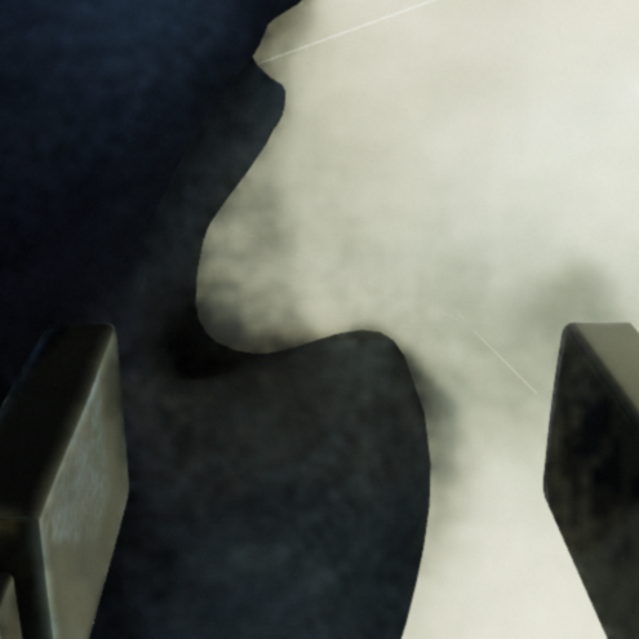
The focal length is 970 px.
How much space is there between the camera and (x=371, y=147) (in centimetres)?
15.0

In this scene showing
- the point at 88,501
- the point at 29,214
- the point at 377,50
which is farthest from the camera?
the point at 377,50

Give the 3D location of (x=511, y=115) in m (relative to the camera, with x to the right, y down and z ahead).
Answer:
(0.028, -0.030, 0.144)

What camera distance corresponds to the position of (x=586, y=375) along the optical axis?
0.311 ft

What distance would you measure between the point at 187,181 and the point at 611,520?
8.9 centimetres

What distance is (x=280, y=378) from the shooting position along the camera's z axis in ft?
0.514

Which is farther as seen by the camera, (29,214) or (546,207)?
(546,207)

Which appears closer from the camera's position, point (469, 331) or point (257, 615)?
point (257, 615)

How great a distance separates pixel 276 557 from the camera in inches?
5.05

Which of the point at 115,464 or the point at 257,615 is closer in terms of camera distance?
the point at 115,464

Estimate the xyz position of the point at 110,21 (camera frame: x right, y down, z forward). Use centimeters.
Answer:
(-2.5, -3.6, 11.8)

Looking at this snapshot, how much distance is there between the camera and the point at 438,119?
147mm

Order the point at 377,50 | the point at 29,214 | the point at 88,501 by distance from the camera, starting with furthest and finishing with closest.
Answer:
the point at 377,50 > the point at 29,214 > the point at 88,501

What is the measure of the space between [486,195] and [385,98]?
2.1cm

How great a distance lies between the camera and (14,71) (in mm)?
107

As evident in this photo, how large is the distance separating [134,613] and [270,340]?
6.3 cm

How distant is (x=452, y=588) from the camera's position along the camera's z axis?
0.188 m

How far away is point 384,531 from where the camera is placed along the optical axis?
14.0 centimetres

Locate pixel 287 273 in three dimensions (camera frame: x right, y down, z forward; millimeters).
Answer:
(-5, -8, 163)

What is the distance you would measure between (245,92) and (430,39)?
2.9cm

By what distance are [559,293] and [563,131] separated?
0.085 feet

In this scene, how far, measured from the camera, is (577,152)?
14.5 centimetres

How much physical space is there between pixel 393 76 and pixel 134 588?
8.2cm
